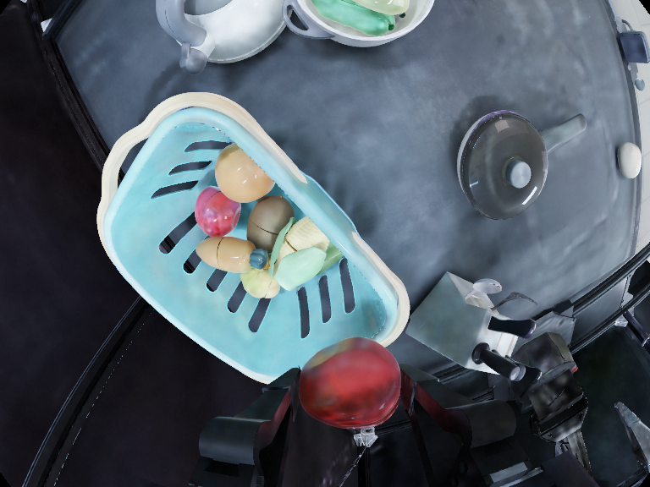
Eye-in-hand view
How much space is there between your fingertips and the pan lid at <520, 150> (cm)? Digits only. 25.7
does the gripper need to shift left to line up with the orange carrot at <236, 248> Yep.
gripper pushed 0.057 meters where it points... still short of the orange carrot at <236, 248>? Yep.
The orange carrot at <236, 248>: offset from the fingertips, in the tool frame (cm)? left: 9.8, up: 5.5, forward: 11.8
